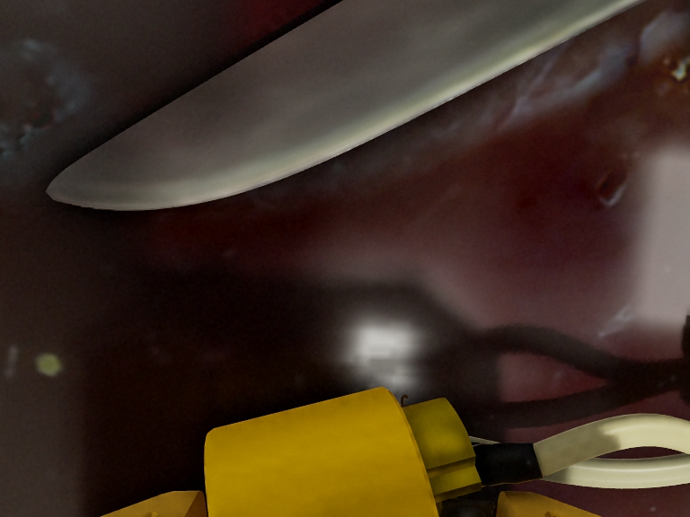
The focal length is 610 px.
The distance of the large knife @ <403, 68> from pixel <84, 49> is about 4.9 cm.
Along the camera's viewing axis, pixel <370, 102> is 8.2 cm out.
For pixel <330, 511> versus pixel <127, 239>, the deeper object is pixel <127, 239>.
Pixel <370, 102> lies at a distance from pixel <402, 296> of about 3.6 cm.
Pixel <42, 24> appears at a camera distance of 9.1 cm.
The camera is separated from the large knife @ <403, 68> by 8.4 cm.
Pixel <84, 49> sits 9.3 cm from the camera.
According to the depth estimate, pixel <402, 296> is 10.5 cm from the camera.
